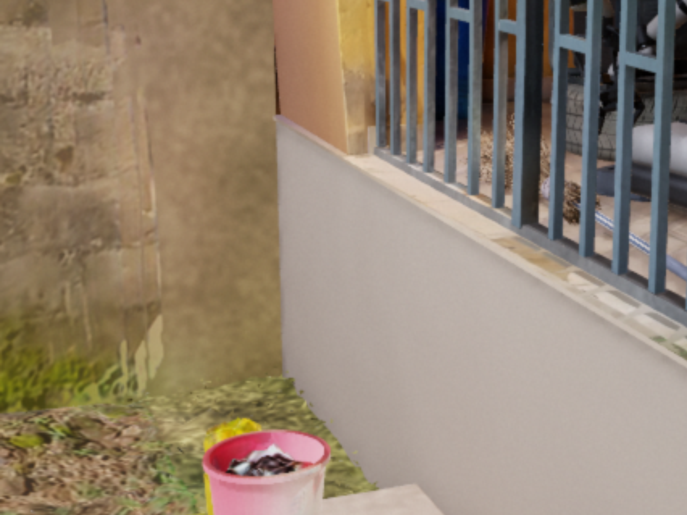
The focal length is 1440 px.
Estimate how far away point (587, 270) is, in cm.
278.8
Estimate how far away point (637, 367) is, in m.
2.454
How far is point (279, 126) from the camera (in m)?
4.663
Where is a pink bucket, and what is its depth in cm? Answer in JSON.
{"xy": [255, 473], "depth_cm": 289.6}
